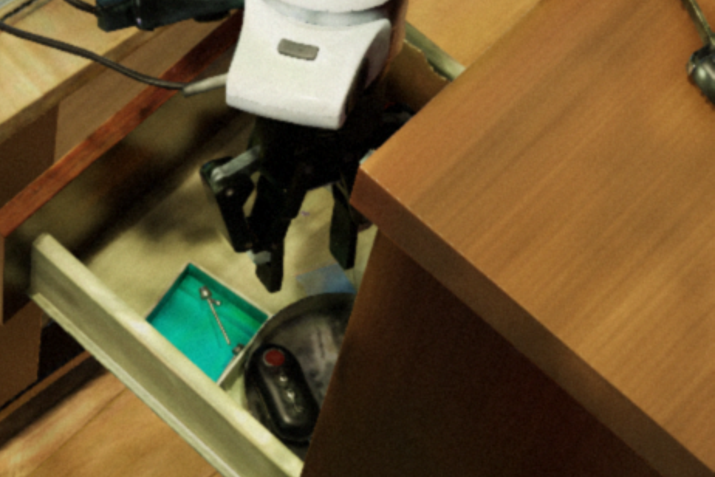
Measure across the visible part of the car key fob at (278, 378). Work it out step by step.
True size ≈ 6.7 cm
Opposite edges: (263, 345), (305, 439)
Size in the image = √((305 - 263)² + (439 - 345)²) = 103 px
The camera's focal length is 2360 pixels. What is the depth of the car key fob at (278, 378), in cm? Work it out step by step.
Depth = focal length × true size / size in the image = 2360 × 6.7 / 103 = 153.5 cm
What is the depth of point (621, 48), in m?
1.061
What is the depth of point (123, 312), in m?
1.460
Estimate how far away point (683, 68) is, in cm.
105.7
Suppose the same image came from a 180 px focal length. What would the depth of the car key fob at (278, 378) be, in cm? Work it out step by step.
Depth = focal length × true size / size in the image = 180 × 6.7 / 103 = 11.7 cm
